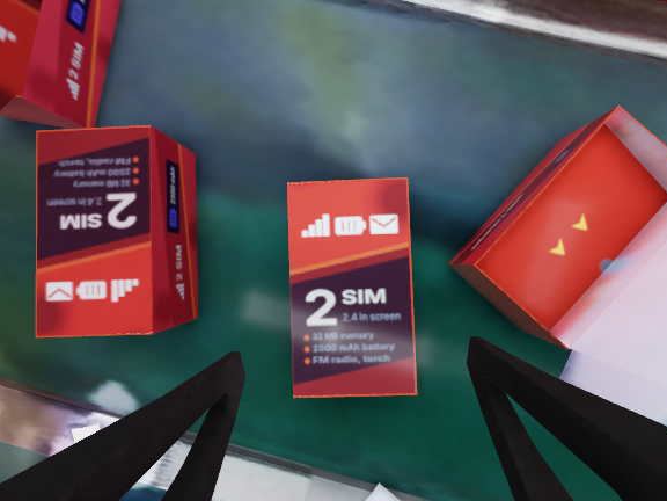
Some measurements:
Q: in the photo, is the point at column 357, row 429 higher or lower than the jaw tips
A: The point at column 357, row 429 is lower in the photo.
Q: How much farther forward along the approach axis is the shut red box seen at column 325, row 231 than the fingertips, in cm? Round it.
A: The shut red box seen at column 325, row 231 is 9 centimeters ahead.
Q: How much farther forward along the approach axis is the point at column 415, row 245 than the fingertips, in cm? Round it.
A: The point at column 415, row 245 is 13 centimeters ahead.
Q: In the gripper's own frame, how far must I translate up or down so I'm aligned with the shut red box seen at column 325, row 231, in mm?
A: The up/down move of the end effector in its own frame that lines it up with the shut red box seen at column 325, row 231 is 22 millimeters up.
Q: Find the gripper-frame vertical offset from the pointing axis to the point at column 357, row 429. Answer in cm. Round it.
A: The TCP, moving up or down in the gripper's frame to center on the point at column 357, row 429, needs to go 15 centimeters down.
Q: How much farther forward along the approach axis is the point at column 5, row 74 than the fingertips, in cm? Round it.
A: The point at column 5, row 74 is 13 centimeters ahead.
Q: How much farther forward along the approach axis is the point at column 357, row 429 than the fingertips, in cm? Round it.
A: The point at column 357, row 429 is 7 centimeters ahead.
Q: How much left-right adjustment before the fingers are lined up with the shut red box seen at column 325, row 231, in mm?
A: I'd say 18 millimeters left.
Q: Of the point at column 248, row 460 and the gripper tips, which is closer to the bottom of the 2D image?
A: The point at column 248, row 460 is nearer the bottom of the 2D image than the gripper tips.
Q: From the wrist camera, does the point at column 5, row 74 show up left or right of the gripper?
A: Left, judging by the image.
